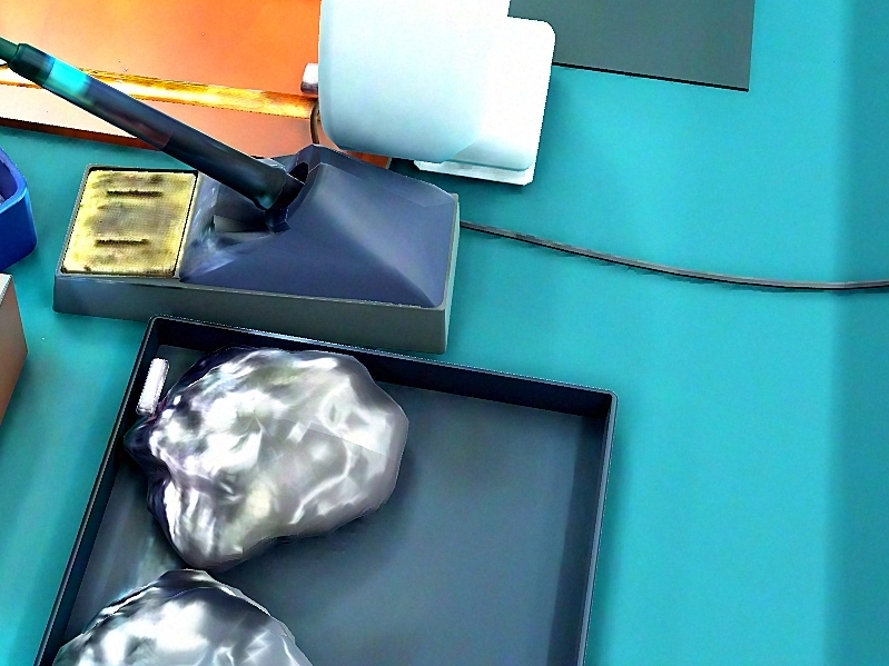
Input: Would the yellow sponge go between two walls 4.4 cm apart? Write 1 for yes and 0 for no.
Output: 0
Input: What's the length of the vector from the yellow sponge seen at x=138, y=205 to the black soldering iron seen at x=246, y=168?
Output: approx. 8.1 cm
